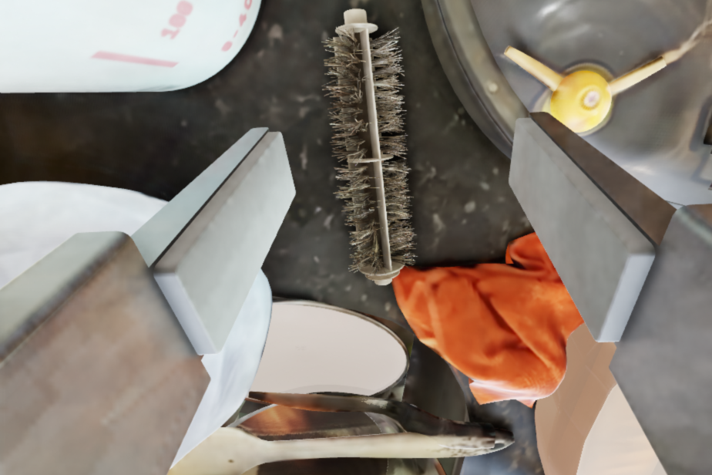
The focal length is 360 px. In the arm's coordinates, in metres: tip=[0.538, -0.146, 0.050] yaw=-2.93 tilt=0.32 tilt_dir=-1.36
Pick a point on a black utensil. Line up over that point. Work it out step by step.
Black utensil: at (472, 431)
Going straight down, the gripper lands at: (401, 132)
Error right in the image ≈ 0.045 m
Error up in the image ≈ -0.233 m
Image right, in the arm's axes = (cos(yaw), sin(yaw)) = (cos(-2.93), sin(-2.93)) = (-0.978, -0.210)
Image up, in the arm's axes = (-sin(yaw), cos(yaw)) = (0.210, -0.978)
Move = error right × image right + error up × image up = 0.045 × (-0.978, -0.210) + (-0.233) × (0.210, -0.978) = (-0.093, 0.218) m
Target = tip + move = (0.538, -0.146) + (-0.093, 0.218) = (0.445, 0.072) m
Distance to move = √((-0.093)² + 0.218²) = 0.237 m
Lined up already (within 0.02 m)? 0.237 ≥ 0.02, so no
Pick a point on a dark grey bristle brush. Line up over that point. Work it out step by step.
Dark grey bristle brush: at (375, 196)
Going straight down, the gripper lands at: (401, 132)
Error right in the image ≈ -0.017 m
Error up in the image ≈ -0.038 m
Image right, in the arm's axes = (cos(yaw), sin(yaw)) = (cos(-2.93), sin(-2.93)) = (-0.978, -0.210)
Image up, in the arm's axes = (-sin(yaw), cos(yaw)) = (0.210, -0.978)
Move = error right × image right + error up × image up = -0.017 × (-0.978, -0.210) + (-0.038) × (0.210, -0.978) = (0.009, 0.041) m
Target = tip + move = (0.538, -0.146) + (0.009, 0.041) = (0.547, -0.105) m
Distance to move = √(0.009² + 0.041²) = 0.042 m
Lined up already (within 0.02 m)? 0.042 ≥ 0.02, so no
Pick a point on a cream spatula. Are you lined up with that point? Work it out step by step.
Cream spatula: at (240, 453)
Going straight down, the gripper lands at: (401, 132)
Error right in the image ≈ -0.124 m
Error up in the image ≈ -0.218 m
Image right, in the arm's axes = (cos(yaw), sin(yaw)) = (cos(-2.93), sin(-2.93)) = (-0.978, -0.210)
Image up, in the arm's axes = (-sin(yaw), cos(yaw)) = (0.210, -0.978)
Move = error right × image right + error up × image up = -0.124 × (-0.978, -0.210) + (-0.218) × (0.210, -0.978) = (0.075, 0.239) m
Target = tip + move = (0.538, -0.146) + (0.075, 0.239) = (0.613, 0.093) m
Distance to move = √(0.075² + 0.239²) = 0.250 m
Lined up (within 0.02 m)? 0.250 ≥ 0.02, so no
